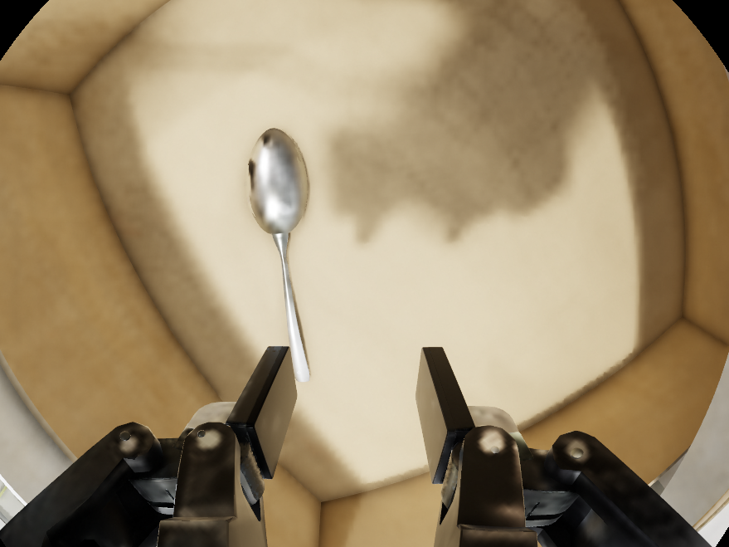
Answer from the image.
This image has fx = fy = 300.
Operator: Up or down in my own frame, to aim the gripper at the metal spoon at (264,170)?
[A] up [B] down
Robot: A
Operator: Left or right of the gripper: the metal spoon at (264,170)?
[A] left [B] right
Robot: A
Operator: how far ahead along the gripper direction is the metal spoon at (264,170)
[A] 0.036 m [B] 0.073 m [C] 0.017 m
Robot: B
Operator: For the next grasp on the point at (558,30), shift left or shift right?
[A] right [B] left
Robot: A
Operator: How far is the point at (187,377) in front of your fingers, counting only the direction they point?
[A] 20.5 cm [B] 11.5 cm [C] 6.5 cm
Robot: C
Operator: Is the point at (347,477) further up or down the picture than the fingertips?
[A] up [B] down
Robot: B
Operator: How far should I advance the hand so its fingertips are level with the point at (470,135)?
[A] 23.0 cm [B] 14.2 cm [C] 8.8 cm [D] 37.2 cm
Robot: C
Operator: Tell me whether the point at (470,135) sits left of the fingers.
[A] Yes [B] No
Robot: B
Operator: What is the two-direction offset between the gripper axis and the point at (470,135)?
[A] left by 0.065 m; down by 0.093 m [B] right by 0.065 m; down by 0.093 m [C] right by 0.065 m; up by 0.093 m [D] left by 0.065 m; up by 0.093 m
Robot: C
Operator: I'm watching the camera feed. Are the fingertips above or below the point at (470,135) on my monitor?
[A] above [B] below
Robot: B
